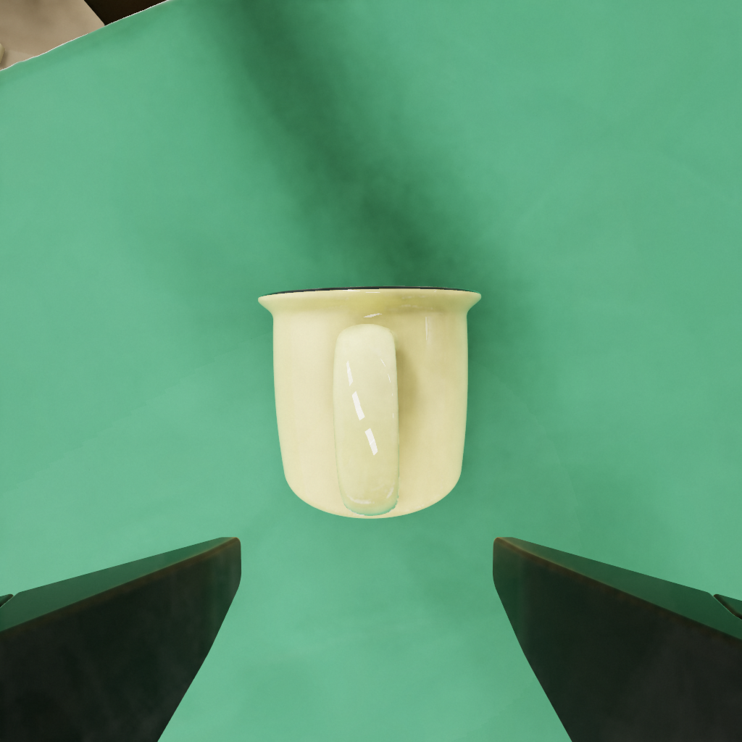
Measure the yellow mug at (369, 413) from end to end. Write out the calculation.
Physical size ≈ 6.7 cm
Opposite edges: (369, 286), (369, 518)
Size in pixels = 518 − 286 = 232 px
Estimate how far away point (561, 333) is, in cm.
19.2
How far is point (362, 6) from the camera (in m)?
0.18
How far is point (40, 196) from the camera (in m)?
0.19
